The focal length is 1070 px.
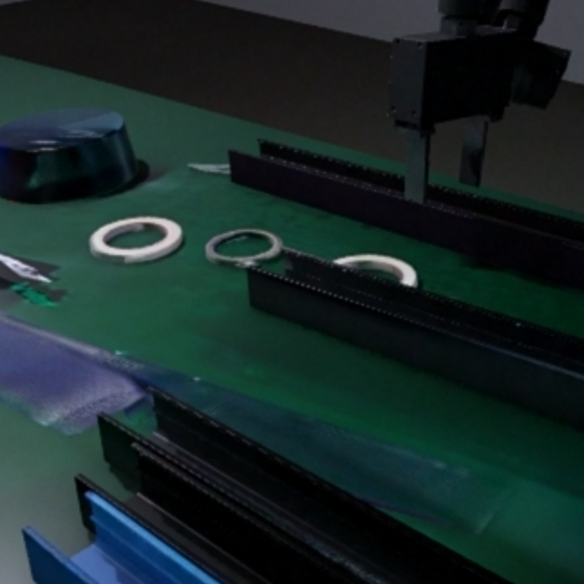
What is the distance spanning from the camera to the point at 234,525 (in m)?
0.738

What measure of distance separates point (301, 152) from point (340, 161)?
7.4cm

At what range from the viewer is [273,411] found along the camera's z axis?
0.914 metres

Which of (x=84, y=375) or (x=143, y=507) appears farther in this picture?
(x=84, y=375)

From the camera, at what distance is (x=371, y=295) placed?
40.97 inches

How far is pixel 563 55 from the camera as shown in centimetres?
125.3

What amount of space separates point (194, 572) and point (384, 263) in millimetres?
540

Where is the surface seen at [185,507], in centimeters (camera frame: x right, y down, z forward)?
(-7.8, 15.7, 78.0)

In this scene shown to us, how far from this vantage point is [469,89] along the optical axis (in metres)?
1.120

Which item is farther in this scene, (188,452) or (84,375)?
(84,375)

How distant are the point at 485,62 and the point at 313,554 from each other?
0.633 m

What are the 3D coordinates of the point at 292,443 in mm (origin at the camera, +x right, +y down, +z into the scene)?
(0, 123, 870)

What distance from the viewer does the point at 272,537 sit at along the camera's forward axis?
0.700 metres

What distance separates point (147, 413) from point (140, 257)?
0.322 m

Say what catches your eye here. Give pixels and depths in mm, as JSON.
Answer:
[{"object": "long dark channel", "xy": [481, 226], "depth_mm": 1134}, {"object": "large dark cylinder", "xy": [42, 158], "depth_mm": 1373}, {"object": "translucent plastic sheet", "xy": [38, 373], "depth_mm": 995}]

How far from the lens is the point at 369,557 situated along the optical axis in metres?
0.738

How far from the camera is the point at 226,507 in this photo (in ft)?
2.389

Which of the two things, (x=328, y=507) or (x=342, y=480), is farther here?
(x=342, y=480)
